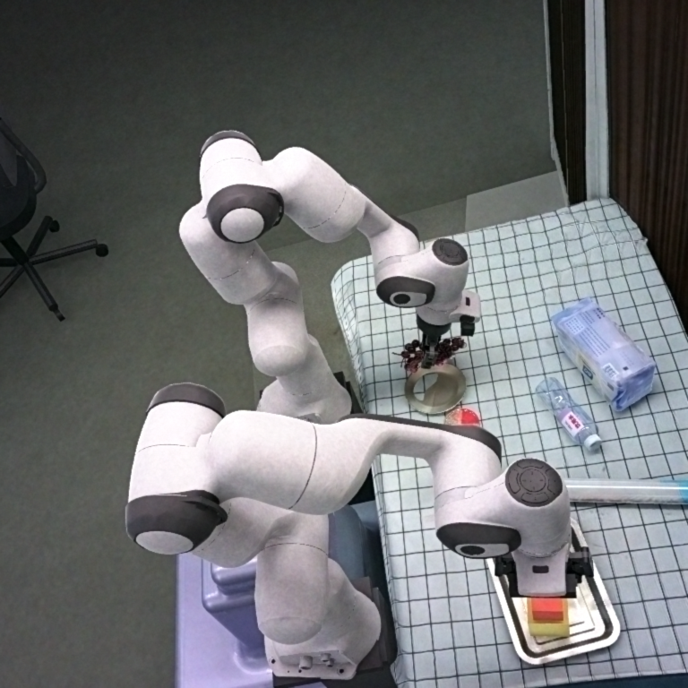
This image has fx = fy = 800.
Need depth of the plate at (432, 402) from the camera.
About 1.77 meters.
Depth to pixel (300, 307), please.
About 1.54 meters.
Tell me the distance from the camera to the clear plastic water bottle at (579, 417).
About 1.60 meters.
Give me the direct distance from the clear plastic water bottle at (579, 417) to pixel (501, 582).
About 0.37 meters.
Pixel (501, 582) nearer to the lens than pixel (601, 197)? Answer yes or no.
Yes.
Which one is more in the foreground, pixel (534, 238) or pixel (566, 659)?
Pixel (566, 659).
